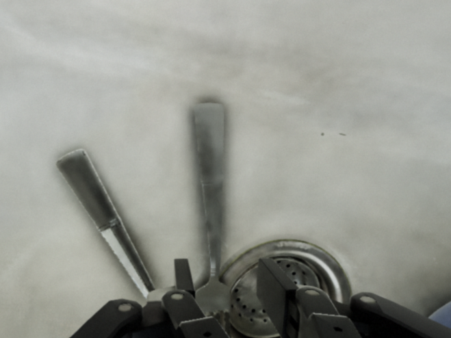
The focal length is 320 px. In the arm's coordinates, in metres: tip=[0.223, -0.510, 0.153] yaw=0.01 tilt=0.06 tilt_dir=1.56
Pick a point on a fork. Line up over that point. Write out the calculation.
Fork: pixel (211, 145)
Spot straight below the gripper: (204, 243)
Offset right in the image: about 0.002 m
Offset up in the image: about 0.069 m
Image right, in the arm's axes = (cos(yaw), sin(yaw)) = (cos(0.01), sin(0.01)) = (1.000, 0.010)
Image up, in the arm's axes = (-sin(yaw), cos(yaw)) = (-0.010, 1.000)
Move = offset right * image right + offset up * image up = 0.002 * (1.000, 0.010) + 0.069 * (-0.010, 1.000) = (0.001, 0.069) m
Target = tip + move = (0.223, -0.510) + (0.001, 0.069) = (0.224, -0.441) m
Length of the move = sqrt(0.001^2 + 0.069^2) = 0.069 m
Lined up before moving (within 0.02 m)? 0.069 >= 0.02, so no
